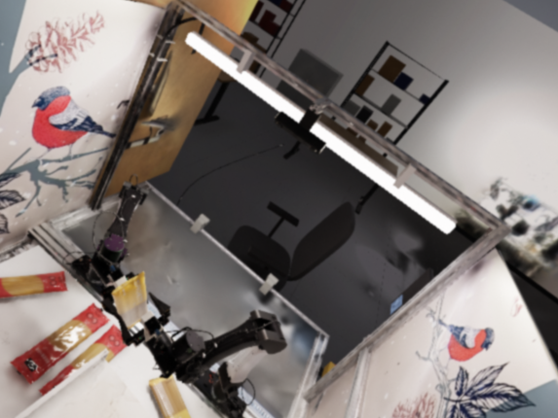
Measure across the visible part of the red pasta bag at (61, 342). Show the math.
Actual size ≈ 8.2 cm
Opposite edges: (53, 331), (69, 353)
Size in pixels = √((69 − 53)² + (353 − 331)²) = 27 px
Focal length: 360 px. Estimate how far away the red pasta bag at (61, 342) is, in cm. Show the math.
Depth = focal length × actual size / size in pixels = 360 × 8.2 / 27 = 109.3 cm
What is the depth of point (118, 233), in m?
1.182
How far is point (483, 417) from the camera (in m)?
0.654
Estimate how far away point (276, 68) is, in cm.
114.2
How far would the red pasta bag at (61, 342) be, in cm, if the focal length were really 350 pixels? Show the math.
Depth = focal length × actual size / size in pixels = 350 × 8.2 / 27 = 106.3 cm
